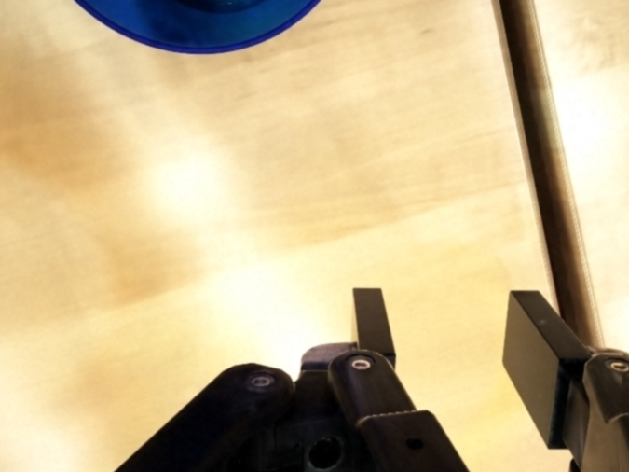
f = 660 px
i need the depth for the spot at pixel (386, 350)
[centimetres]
13.3 cm
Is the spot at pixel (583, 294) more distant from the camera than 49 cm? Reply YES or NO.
NO
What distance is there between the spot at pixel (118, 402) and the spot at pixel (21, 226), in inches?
3.6 in
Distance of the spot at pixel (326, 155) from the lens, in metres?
0.273 m
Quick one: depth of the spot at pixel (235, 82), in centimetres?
26.1 cm
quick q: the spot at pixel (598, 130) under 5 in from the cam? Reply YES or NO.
NO
